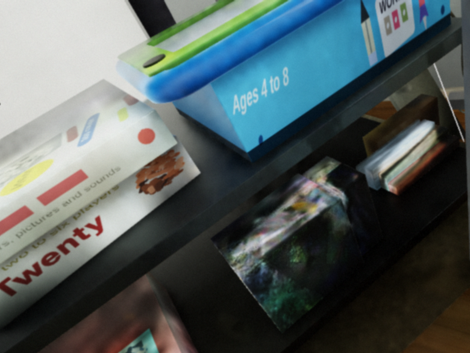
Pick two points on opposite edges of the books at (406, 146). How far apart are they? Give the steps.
Physical size ≈ 11.3 cm
Edge pixels: (386, 119), (426, 173)
Apparent size = √((426 - 386)² + (173 - 119)²) = 67 px
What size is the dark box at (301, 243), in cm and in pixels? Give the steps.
Physical size ≈ 14.2 cm
Edge pixels: (245, 286), (345, 210)
Apparent size = √((345 - 245)² + (286 - 210)²) = 126 px
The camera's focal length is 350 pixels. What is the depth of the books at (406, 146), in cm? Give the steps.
Distance from the camera = focal length × physical size / apparent size = 350 × 11.3 / 67 = 59.0 cm
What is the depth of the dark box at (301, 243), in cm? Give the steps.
Distance from the camera = focal length × physical size / apparent size = 350 × 14.2 / 126 = 39.4 cm
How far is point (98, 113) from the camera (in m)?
0.383
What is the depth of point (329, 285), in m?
0.453
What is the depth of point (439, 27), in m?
0.419
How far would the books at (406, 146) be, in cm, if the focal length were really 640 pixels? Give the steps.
Distance from the camera = focal length × physical size / apparent size = 640 × 11.3 / 67 = 107.9 cm
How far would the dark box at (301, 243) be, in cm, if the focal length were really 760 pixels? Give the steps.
Distance from the camera = focal length × physical size / apparent size = 760 × 14.2 / 126 = 85.7 cm
